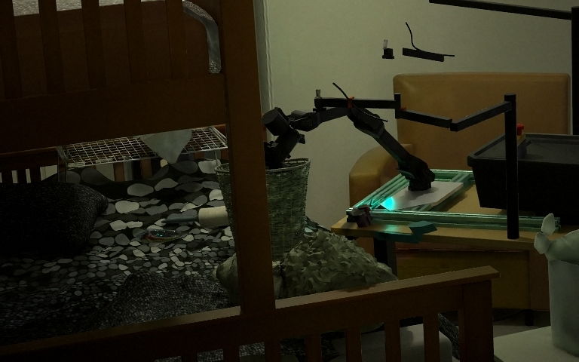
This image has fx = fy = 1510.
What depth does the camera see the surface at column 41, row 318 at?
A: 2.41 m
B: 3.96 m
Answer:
B
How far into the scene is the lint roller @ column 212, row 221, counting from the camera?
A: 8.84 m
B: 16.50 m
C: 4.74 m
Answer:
C
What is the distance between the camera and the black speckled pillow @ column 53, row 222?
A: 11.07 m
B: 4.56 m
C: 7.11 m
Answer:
B
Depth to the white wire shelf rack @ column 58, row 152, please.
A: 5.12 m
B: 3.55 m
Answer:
A
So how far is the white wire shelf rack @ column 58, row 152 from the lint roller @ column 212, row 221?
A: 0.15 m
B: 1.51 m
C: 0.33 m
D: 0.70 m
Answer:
D
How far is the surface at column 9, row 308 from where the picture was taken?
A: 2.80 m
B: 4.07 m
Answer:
B
